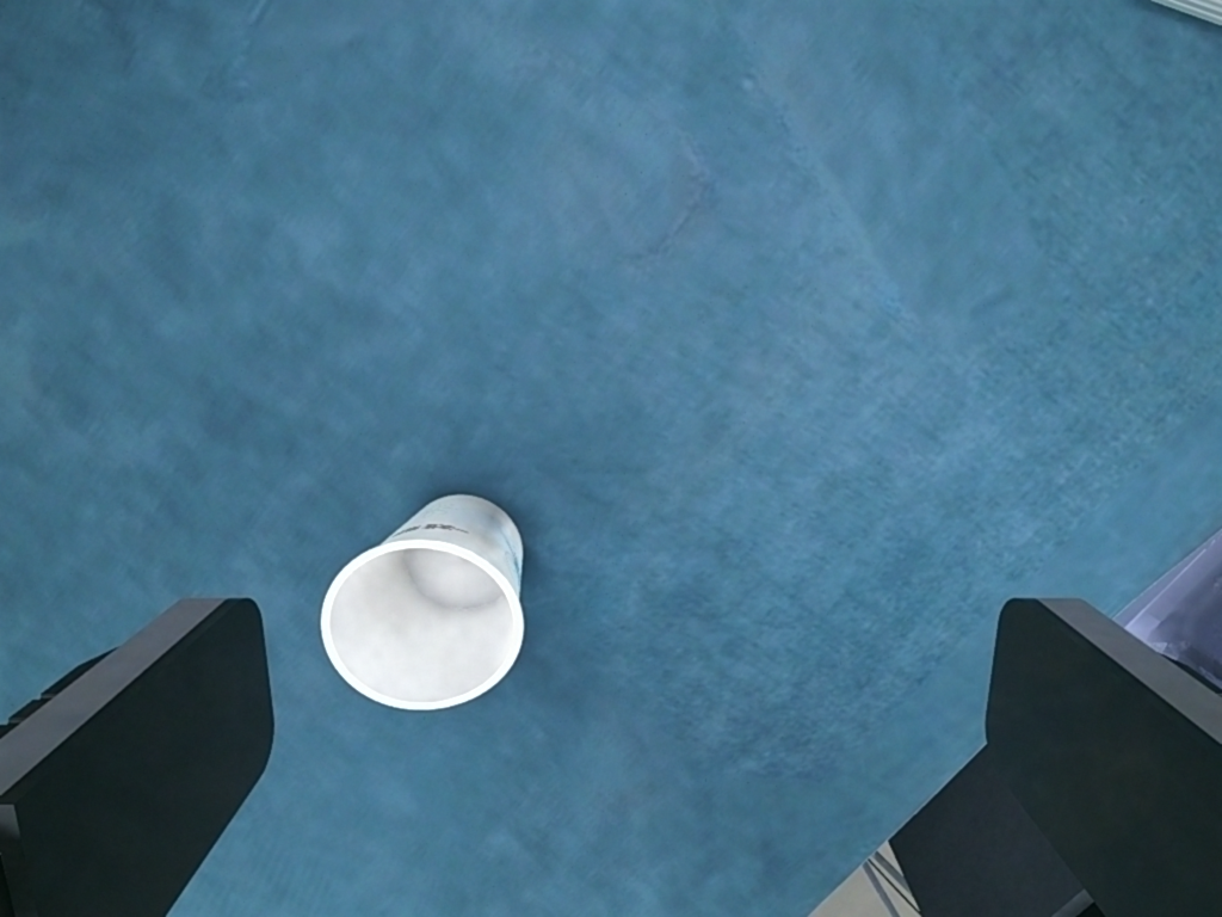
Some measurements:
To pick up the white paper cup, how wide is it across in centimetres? Roughly 8.7 centimetres
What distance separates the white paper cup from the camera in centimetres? Roughly 36.3 centimetres
